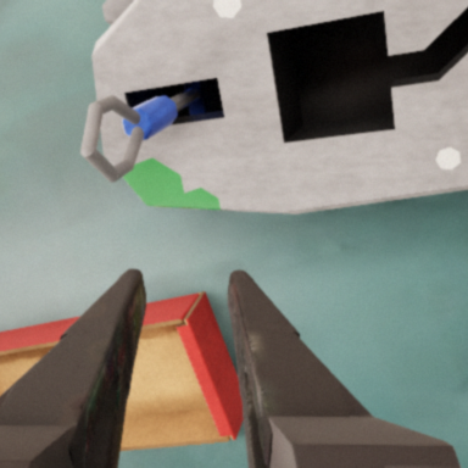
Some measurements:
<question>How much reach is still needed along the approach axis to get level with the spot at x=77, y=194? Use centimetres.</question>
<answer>18.4</answer>
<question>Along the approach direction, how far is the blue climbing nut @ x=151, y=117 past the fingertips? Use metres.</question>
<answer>0.056</answer>
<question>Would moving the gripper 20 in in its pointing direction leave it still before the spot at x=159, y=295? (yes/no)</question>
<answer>no</answer>
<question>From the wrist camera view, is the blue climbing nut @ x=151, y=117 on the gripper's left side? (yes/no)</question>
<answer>yes</answer>
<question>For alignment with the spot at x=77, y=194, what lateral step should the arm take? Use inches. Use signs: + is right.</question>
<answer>-2.7</answer>
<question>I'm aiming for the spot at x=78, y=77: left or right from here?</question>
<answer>left</answer>
